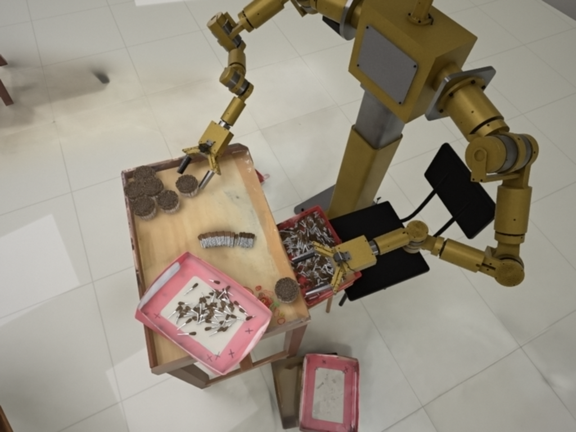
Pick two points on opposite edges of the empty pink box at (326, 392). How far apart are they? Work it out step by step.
Actual span ≈ 25.2 cm
Opposite edges: (300, 392), (358, 393)
Span in the image = √((358 - 300)² + (393 - 392)²) = 58 px
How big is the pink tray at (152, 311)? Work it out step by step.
Actual span ≈ 34.6 cm
Opposite edges: (155, 278), (253, 347)
Span in the image = √((253 - 155)² + (347 - 278)²) = 120 px
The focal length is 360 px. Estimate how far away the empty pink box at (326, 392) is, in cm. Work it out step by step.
Depth = focal length · actual span / span in the image = 360 · 25.2 / 58 = 156.4 cm
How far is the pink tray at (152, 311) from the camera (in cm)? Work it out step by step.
Depth = focal length · actual span / span in the image = 360 · 34.6 / 120 = 103.8 cm
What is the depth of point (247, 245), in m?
1.183
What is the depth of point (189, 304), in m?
1.032
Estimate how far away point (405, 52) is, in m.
1.043
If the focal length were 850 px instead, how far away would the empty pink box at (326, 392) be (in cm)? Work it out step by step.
Depth = focal length · actual span / span in the image = 850 · 25.2 / 58 = 369.3 cm
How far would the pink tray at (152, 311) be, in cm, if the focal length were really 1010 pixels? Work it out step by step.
Depth = focal length · actual span / span in the image = 1010 · 34.6 / 120 = 291.2 cm
